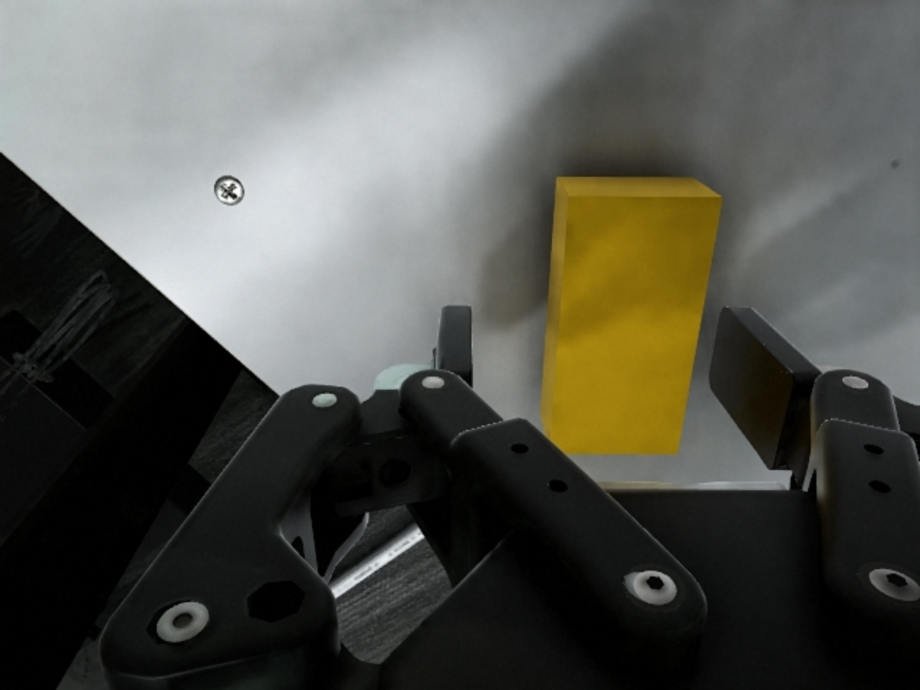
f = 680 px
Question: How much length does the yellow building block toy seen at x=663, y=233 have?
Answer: Around 6.6 cm, longest side.

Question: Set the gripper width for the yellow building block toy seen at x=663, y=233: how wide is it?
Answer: Somewhere near 3.5 cm.

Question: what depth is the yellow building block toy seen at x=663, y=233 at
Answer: Estimated at 14.4 cm.

